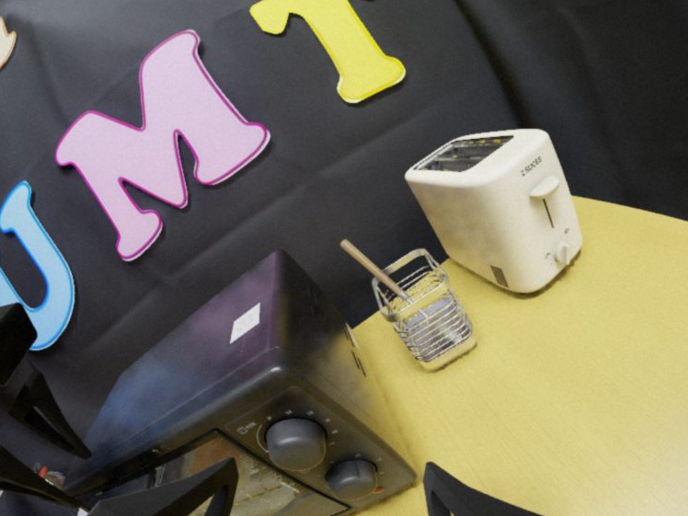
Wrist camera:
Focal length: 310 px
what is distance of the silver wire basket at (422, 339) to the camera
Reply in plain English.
About 38.0 centimeters.

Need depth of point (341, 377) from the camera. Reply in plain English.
It's 21.5 centimeters away.

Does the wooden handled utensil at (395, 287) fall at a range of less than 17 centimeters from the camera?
nope

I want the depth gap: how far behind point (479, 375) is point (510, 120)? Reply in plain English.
Point (510, 120) is 40.9 centimeters farther back.

